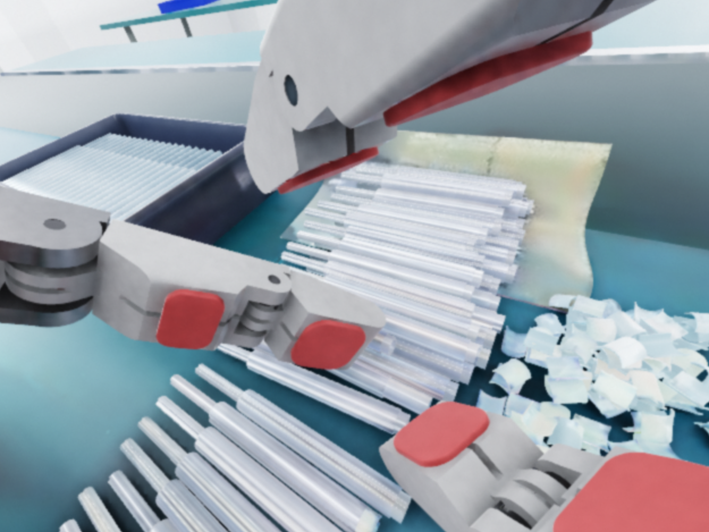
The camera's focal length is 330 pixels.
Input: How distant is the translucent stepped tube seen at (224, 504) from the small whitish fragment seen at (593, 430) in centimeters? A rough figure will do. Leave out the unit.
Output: 16
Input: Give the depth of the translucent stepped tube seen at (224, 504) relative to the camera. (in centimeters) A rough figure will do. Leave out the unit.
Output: 13
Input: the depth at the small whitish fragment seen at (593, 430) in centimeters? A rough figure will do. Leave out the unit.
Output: 15
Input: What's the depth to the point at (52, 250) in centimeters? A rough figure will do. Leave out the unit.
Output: 9
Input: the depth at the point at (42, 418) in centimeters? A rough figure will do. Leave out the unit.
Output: 18
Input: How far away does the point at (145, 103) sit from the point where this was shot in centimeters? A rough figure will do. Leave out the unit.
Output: 69
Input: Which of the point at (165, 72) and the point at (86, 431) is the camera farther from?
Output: point at (165, 72)
